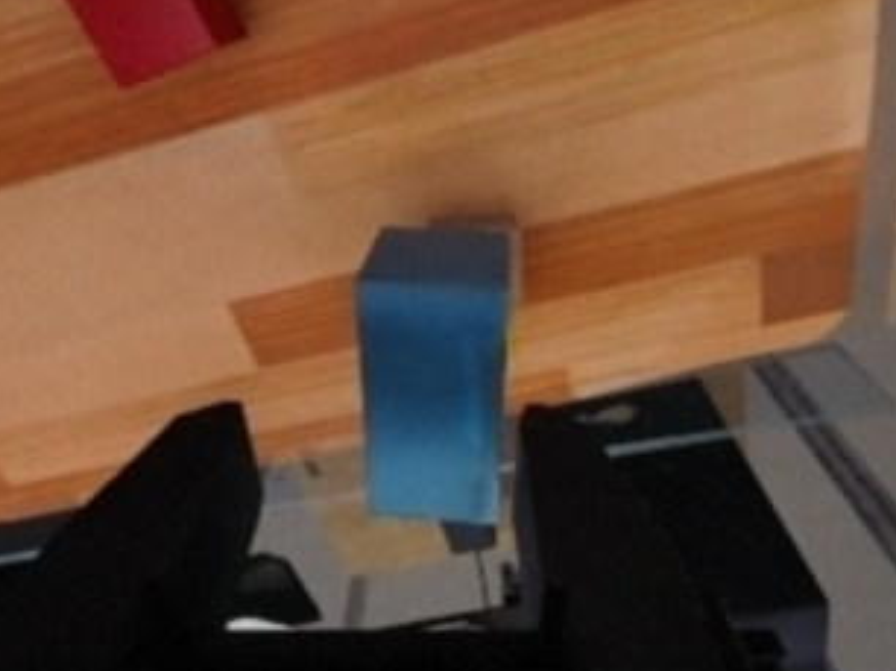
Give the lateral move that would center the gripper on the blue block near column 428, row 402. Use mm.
Right by 7 mm.
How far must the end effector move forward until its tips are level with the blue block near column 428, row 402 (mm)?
16 mm.
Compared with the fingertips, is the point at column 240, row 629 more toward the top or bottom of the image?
Bottom.
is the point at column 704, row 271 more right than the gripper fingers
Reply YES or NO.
YES.
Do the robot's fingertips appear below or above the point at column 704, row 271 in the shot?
Below.
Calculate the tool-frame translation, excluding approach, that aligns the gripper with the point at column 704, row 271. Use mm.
Right by 103 mm; down by 22 mm.
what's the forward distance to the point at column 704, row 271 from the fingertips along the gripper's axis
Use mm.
118 mm.
